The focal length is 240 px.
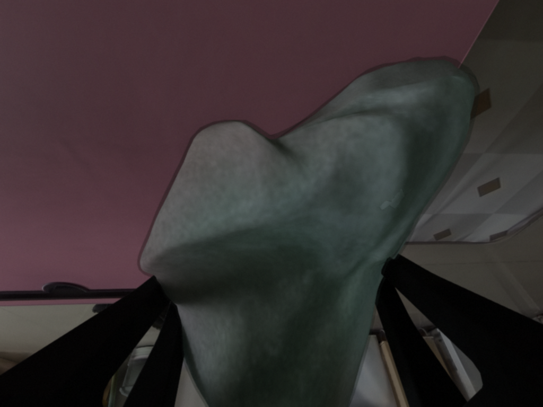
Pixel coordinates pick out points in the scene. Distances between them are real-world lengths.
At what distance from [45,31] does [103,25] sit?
24 millimetres

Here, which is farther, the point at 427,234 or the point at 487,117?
the point at 427,234

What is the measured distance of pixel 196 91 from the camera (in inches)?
4.57

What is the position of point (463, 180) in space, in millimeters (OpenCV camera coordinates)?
(432, -51, 536)

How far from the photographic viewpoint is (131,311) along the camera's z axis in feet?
0.214

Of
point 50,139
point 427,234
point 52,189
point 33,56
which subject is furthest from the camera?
point 427,234

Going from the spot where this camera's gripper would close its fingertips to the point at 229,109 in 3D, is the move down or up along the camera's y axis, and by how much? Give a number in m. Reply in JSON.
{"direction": "up", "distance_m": 0.073}

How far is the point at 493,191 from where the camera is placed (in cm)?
56.6

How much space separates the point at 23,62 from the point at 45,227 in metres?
0.132

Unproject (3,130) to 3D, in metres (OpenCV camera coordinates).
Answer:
(-0.140, -0.038, 0.125)

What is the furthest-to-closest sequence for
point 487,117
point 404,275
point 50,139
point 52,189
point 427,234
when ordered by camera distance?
1. point 427,234
2. point 487,117
3. point 52,189
4. point 50,139
5. point 404,275

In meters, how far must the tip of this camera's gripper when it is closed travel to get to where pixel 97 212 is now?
0.147

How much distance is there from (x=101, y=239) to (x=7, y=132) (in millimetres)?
99

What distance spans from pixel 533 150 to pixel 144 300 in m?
0.715

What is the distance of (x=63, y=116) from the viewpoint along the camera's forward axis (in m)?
0.121

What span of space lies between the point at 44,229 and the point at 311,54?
227mm

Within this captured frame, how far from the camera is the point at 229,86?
115 millimetres

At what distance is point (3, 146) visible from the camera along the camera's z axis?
0.431 ft

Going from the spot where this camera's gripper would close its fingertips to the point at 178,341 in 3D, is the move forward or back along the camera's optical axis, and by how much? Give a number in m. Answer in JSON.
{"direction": "back", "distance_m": 0.021}

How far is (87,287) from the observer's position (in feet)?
0.855

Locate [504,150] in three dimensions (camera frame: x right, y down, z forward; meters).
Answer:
(0.467, -0.107, 0.478)

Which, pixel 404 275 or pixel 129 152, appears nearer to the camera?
pixel 404 275

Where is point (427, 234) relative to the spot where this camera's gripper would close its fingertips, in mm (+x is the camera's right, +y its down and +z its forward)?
(446, 66, 577)

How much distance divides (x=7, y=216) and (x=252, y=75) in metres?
0.204

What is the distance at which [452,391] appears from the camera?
78mm

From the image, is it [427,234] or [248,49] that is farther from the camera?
[427,234]

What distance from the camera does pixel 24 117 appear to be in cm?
12.1
